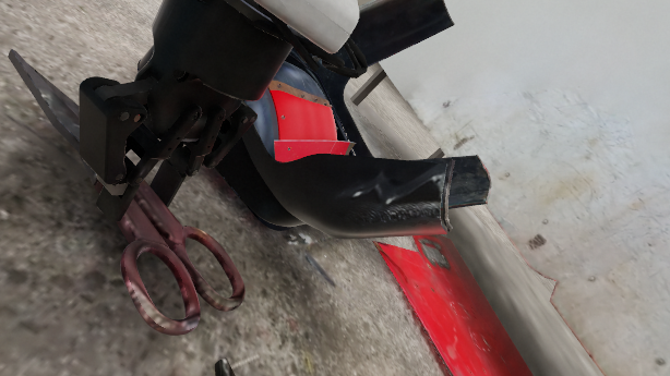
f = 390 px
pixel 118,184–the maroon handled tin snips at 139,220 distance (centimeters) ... 3.8
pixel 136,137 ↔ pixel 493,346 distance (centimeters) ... 72.2
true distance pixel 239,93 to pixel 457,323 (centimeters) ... 59.0
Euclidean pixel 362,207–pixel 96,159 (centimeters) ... 19.3
